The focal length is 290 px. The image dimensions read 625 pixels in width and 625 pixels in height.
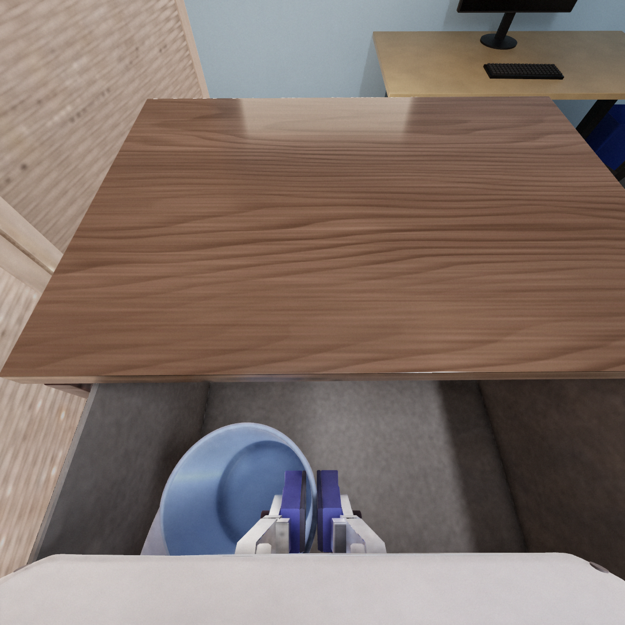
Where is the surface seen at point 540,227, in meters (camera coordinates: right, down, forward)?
(0.169, -0.063, 0.213)

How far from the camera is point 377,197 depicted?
0.23 metres

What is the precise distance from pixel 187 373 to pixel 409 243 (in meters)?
0.17

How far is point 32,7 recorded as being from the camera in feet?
0.82

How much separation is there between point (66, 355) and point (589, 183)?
398mm

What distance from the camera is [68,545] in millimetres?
157

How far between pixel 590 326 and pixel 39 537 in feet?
1.05

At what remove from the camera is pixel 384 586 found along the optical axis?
0.09 m

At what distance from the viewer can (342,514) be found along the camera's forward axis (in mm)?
134

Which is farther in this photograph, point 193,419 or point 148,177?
point 193,419

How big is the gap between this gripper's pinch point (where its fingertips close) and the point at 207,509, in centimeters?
8.9

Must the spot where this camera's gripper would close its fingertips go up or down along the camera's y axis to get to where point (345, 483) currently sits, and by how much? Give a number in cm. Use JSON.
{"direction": "down", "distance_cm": 9.0}

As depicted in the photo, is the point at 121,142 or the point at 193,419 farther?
the point at 121,142

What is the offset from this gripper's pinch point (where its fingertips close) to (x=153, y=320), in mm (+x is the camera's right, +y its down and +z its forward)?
(-96, -96, 9)

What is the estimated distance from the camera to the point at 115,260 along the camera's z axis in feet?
0.65

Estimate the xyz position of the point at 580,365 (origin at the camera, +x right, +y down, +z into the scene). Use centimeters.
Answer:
(15.0, 3.0, 16.1)

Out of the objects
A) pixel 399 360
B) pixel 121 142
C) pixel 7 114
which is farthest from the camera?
pixel 121 142

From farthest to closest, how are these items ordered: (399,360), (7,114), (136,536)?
1. (7,114)
2. (136,536)
3. (399,360)

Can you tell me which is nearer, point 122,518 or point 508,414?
point 122,518

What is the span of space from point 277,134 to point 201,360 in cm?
22.7

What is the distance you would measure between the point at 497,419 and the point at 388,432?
127 mm

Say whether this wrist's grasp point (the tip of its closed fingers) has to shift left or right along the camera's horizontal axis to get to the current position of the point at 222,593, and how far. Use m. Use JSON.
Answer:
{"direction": "left", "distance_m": 0.026}

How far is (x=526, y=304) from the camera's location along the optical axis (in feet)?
0.59

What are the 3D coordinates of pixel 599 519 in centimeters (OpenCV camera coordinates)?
(21.7, 15.6, 21.7)

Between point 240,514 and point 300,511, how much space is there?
0.12 m

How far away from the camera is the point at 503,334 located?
0.17m

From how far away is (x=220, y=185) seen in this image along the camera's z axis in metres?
0.24
